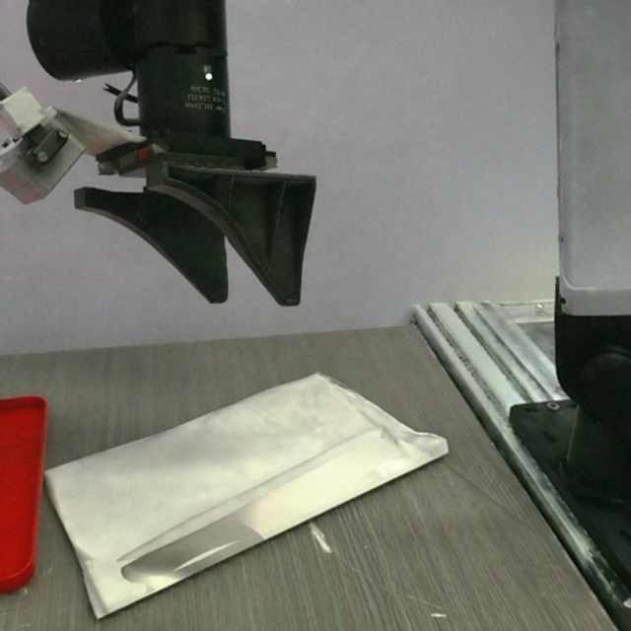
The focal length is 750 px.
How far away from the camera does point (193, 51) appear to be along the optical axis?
0.444m

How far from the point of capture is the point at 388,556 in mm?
468

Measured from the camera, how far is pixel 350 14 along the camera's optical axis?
65.6 centimetres

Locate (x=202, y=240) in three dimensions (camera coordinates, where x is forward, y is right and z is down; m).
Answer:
(0.524, -0.079, -0.053)

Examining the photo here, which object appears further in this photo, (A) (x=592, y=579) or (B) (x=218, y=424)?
(B) (x=218, y=424)

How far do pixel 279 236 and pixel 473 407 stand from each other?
0.290 m

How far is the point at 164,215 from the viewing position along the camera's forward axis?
50.6cm

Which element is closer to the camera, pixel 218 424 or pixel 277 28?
pixel 218 424

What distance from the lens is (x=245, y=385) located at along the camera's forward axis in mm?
644

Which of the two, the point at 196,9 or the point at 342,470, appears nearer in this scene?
the point at 196,9

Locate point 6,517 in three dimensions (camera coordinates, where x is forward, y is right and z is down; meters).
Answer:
(0.493, -0.203, 0.133)

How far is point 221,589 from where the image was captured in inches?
17.41

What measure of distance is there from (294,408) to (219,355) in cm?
12.2

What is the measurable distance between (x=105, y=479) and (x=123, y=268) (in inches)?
10.23

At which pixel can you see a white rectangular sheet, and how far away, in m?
(269, 467), 0.533 m

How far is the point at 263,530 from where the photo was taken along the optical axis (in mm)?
475

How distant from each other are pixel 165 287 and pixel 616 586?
1.565 feet

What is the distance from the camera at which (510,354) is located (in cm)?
70.6
